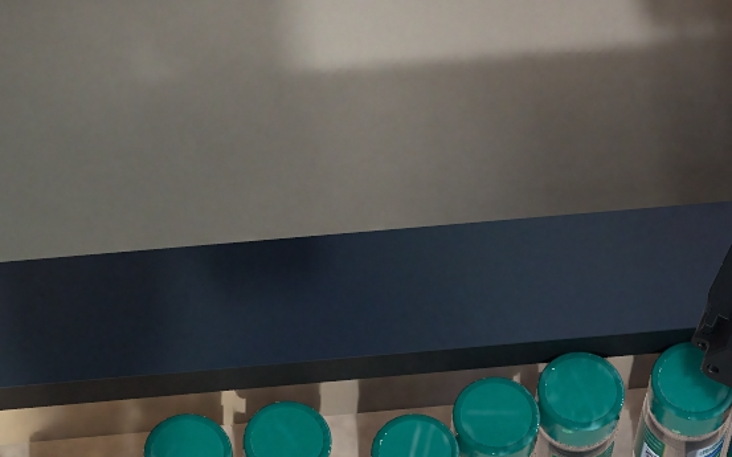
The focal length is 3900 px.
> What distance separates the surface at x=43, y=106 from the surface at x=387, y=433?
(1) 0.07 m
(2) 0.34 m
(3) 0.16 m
2
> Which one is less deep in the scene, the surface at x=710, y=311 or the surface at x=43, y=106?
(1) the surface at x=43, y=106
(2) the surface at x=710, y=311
2
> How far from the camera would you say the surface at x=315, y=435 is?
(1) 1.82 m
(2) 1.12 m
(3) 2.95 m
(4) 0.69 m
1
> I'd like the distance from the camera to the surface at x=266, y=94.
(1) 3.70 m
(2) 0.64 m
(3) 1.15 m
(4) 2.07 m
4
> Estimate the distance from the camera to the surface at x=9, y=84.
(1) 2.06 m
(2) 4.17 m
1
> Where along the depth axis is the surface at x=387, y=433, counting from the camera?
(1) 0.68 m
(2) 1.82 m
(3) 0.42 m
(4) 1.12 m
2
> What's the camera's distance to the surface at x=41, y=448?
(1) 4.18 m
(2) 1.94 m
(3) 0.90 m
2
